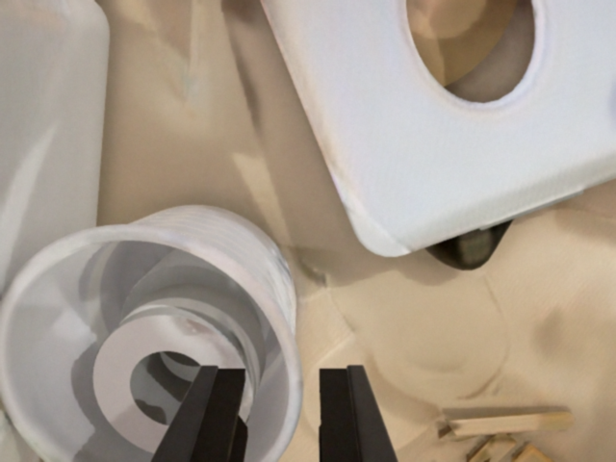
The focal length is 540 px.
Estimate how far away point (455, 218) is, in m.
0.186
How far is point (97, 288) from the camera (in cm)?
21.2
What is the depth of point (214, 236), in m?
0.173
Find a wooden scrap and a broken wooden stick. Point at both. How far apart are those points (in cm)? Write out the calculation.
Wooden scrap: pixel (500, 441), depth ≈ 23.2 cm
Broken wooden stick: pixel (563, 422), depth ≈ 22.7 cm
Offset in the image plane ≈ 2.6 cm
Depth offset = 23.2 - 22.7 = 0.5 cm
Straight-line distance = √(offset in the image plane² + depth offset²) = √(2.6² + 0.5²) = 2.6 cm
